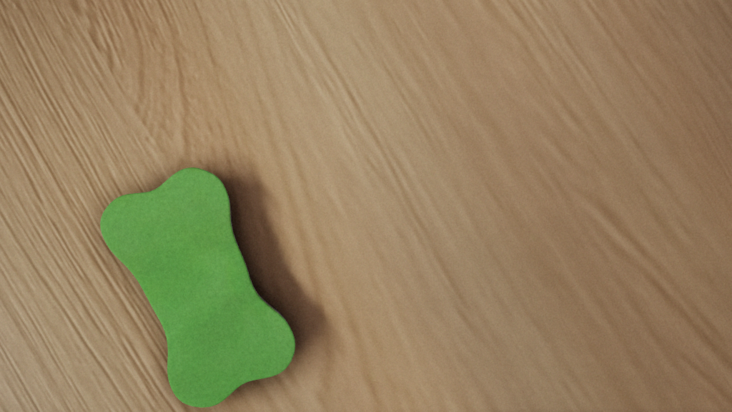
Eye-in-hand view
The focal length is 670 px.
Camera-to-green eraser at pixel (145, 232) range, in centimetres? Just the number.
20.4
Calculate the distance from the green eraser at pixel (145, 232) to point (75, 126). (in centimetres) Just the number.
4.9
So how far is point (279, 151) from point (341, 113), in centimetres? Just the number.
2.6
